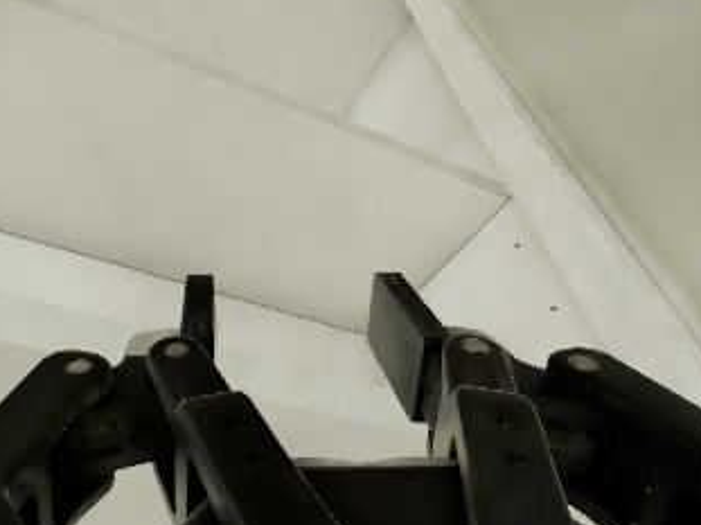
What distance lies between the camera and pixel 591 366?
130 millimetres

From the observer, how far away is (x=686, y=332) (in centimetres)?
41.5

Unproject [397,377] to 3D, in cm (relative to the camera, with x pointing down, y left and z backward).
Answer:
(2.7, -0.9, -15.3)

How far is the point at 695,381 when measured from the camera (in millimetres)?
399

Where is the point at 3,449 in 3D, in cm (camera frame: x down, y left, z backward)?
(2.8, 5.2, -8.5)

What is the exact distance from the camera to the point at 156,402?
0.369 ft

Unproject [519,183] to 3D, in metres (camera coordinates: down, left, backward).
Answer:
(-0.069, -0.135, -0.575)

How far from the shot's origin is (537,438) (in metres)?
0.100

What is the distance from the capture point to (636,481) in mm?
129

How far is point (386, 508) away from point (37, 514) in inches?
2.10

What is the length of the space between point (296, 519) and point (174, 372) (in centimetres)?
4.2

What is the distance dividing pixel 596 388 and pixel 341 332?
2.119ft

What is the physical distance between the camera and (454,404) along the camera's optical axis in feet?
0.361

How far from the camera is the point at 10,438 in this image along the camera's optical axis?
0.087 m

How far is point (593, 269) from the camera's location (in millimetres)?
482

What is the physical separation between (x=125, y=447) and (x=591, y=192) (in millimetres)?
450
